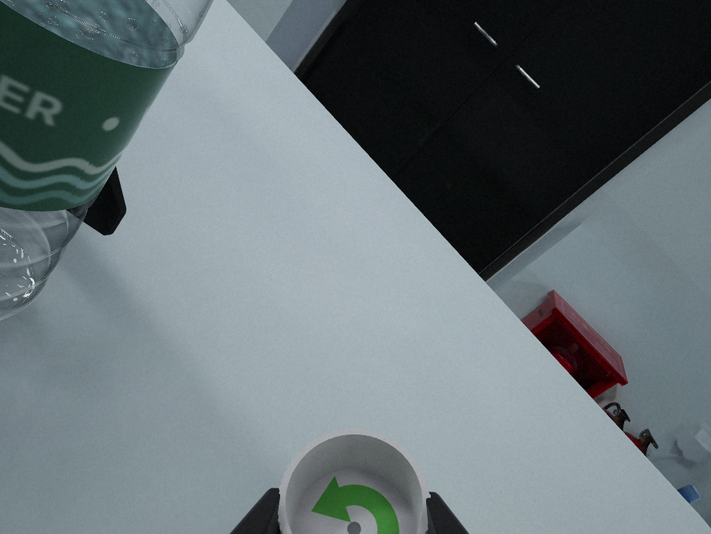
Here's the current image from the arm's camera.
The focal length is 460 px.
The z-distance from the camera to the spot at pixel 53,145 is 0.121 m.
The spot at pixel 339,497 is at a depth of 0.111 m.
From where the picture was taken, the spot at pixel 239,180 is about 0.363 m away.
The Euclidean distance from the spot at pixel 53,145 to the spot at pixel 189,308 measures 0.132 m.
A string stretched from the spot at pixel 284,480 to the spot at pixel 239,180 would measure 0.298 m.
